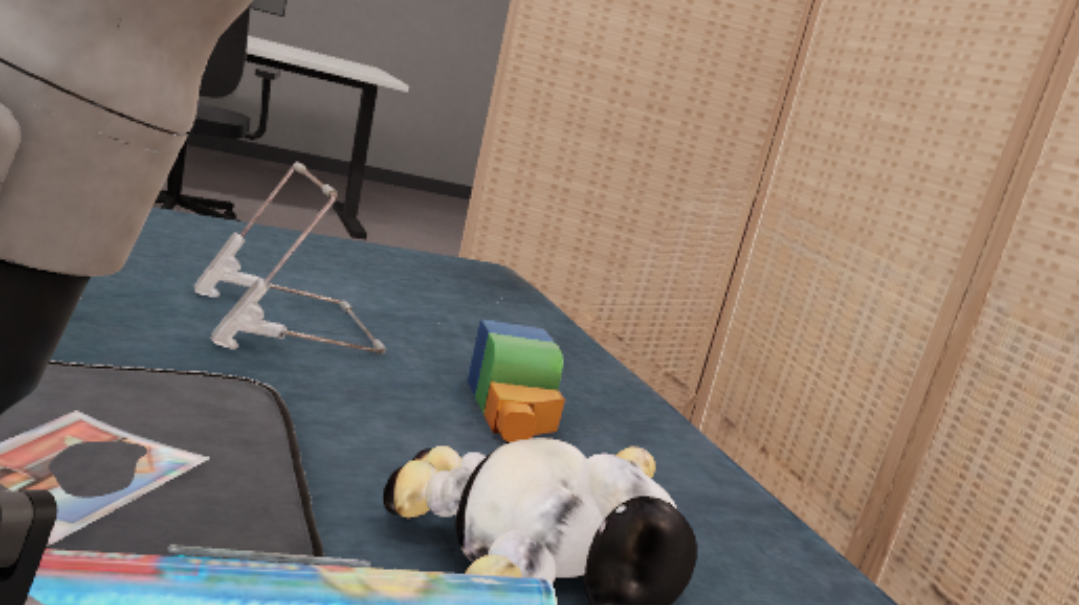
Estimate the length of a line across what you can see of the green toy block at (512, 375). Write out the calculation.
Physical size ≈ 7.0 cm
Endpoints: (479, 371), (559, 382)
Size in pixels = √((559 − 479)² + (382 − 371)²) = 81 px
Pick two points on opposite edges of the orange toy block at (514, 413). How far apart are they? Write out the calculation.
Physical size ≈ 6.5 cm
Endpoints: (484, 409), (559, 419)
Size in pixels = √((559 − 484)² + (419 − 409)²) = 76 px
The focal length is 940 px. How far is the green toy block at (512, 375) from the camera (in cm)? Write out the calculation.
Depth = focal length × physical size / size in pixels = 940 × 7.0 / 81 = 81.2 cm
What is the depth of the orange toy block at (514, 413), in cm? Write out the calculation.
Depth = focal length × physical size / size in pixels = 940 × 6.5 / 76 = 80.4 cm
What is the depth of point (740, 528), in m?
0.739
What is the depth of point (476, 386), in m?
0.851
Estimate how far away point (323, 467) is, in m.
0.651
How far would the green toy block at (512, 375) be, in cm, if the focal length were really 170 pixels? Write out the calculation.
Depth = focal length × physical size / size in pixels = 170 × 7.0 / 81 = 14.7 cm
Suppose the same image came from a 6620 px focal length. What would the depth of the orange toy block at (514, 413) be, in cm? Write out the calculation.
Depth = focal length × physical size / size in pixels = 6620 × 6.5 / 76 = 566.2 cm
